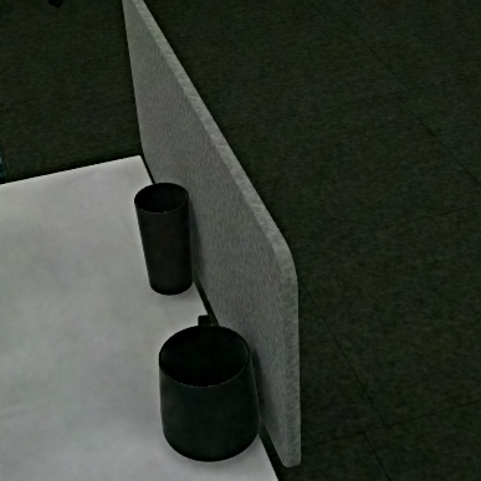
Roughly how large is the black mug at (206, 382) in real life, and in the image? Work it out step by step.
True size ≈ 17.8 cm
Opposite edges: (199, 315), (215, 462)
Size in pixels = √((215 - 199)² + (462 - 315)²) = 148 px
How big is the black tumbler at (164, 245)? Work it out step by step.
True size ≈ 16.2 cm
Opposite edges: (160, 182), (168, 295)
Size in pixels = √((168 - 160)² + (295 - 182)²) = 113 px
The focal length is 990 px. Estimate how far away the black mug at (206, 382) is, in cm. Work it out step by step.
Depth = focal length × true size / size in pixels = 990 × 17.8 / 148 = 119.1 cm
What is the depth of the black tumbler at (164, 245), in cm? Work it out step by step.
Depth = focal length × true size / size in pixels = 990 × 16.2 / 113 = 141.9 cm
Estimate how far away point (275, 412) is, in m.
1.130
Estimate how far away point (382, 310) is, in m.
2.223
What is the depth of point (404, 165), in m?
2.657
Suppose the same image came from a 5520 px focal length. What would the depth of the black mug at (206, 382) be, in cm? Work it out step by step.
Depth = focal length × true size / size in pixels = 5520 × 17.8 / 148 = 663.9 cm
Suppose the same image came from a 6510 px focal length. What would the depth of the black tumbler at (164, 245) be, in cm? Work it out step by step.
Depth = focal length × true size / size in pixels = 6510 × 16.2 / 113 = 933.3 cm
